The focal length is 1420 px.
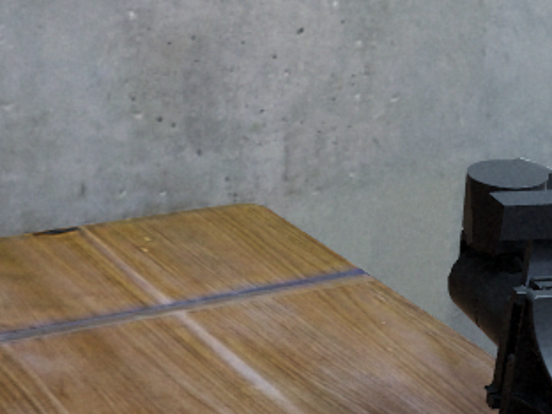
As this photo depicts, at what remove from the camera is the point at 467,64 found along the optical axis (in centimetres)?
170.3

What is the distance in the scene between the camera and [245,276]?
1414 mm

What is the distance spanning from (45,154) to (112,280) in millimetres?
176

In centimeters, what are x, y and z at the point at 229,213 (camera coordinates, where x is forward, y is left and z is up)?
(158.0, 5.2, -0.7)

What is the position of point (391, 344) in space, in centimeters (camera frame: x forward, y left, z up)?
(129.1, -10.5, -12.4)

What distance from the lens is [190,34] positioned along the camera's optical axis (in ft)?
4.964

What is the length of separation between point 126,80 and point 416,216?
0.436 metres

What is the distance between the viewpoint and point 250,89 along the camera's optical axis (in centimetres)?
157.1

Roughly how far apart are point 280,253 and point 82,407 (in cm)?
39.0

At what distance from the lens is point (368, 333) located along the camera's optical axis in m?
1.309

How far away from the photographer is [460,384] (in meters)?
1.224

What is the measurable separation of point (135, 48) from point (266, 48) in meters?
0.157

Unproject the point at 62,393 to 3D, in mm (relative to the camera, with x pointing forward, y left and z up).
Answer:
(1160, 176, -154)

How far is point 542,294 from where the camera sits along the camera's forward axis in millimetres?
934

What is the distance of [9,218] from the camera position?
1480 mm

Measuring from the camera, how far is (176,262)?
1437mm

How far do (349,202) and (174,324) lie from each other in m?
0.441

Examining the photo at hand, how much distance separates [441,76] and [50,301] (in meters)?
0.596
